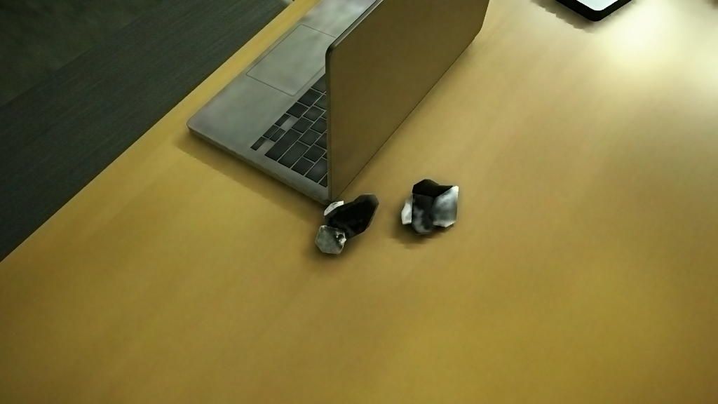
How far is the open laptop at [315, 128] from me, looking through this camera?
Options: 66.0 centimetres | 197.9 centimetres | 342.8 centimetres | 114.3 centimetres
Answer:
66.0 centimetres
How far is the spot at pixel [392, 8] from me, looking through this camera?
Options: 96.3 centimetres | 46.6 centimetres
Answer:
46.6 centimetres
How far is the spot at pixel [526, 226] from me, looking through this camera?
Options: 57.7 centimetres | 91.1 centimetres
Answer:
57.7 centimetres
